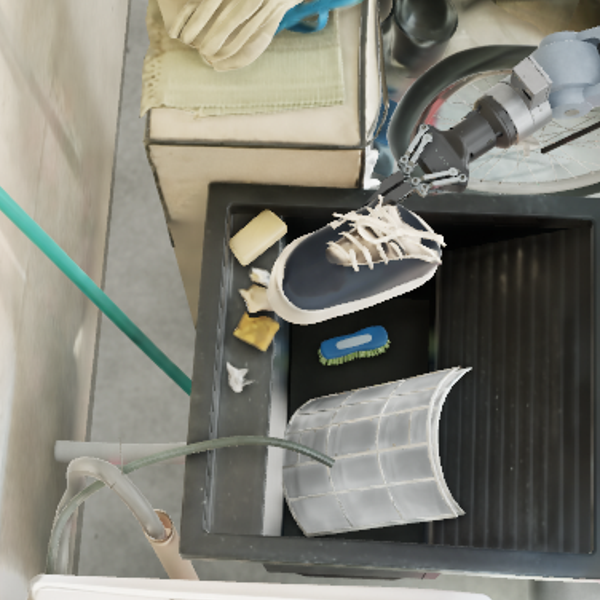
The navy blue sneaker @ (x=313, y=284) is how far from the camera (m)? Answer in JSON.

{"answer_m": 1.84}

Give me the depth of the beige box @ (x=351, y=158). Measure in m. Answer in JSON.

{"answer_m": 2.34}

Judging from the image, how far is the grey drain hose @ (x=128, y=493) from the beige box @ (x=351, y=158) (m)? Answer in JSON.

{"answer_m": 0.58}

I'm wondering how far the navy blue sneaker @ (x=313, y=284) is from the teal pole @ (x=72, y=273). Measure in m. Answer in JSON.

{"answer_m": 0.63}

Checking: how far is pixel (x=230, y=305) from the translucent curved grid panel @ (x=367, y=463) (m)? Answer in JSON.

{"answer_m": 0.31}

